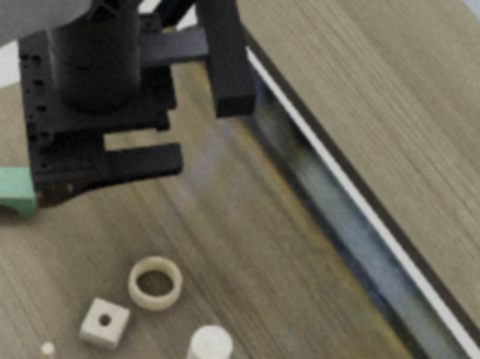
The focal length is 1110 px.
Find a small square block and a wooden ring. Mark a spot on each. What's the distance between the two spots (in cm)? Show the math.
Small square block: at (106, 311), depth ≈ 84.6 cm
Wooden ring: at (160, 304), depth ≈ 86.1 cm
Offset across the image ≈ 4.0 cm
Depth offset = 86.1 − 84.6 = 1.5 cm
Total distance = √(offset across the image² + depth offset²) = √(4.0² + 1.5²) = 4.3 cm
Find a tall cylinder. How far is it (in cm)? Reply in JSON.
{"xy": [218, 343], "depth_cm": 76.1}
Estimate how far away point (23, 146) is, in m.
0.937
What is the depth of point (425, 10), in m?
0.913
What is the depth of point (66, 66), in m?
0.686
